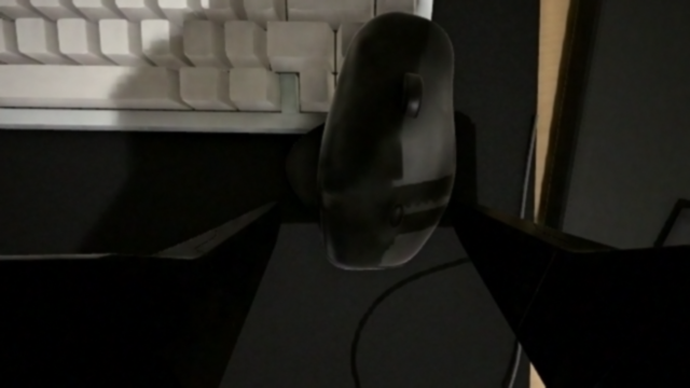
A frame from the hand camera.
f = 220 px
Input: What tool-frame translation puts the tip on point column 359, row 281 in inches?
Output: 0.0 inches to the left; 2.3 inches down; 0.3 inches forward
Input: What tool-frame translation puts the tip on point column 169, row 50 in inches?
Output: 3.5 inches to the left; 2.8 inches up; 0.8 inches forward
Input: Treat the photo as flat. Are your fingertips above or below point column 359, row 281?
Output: above
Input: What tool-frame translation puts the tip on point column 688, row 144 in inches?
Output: 7.2 inches to the right; 1.1 inches up; 1.0 inches forward
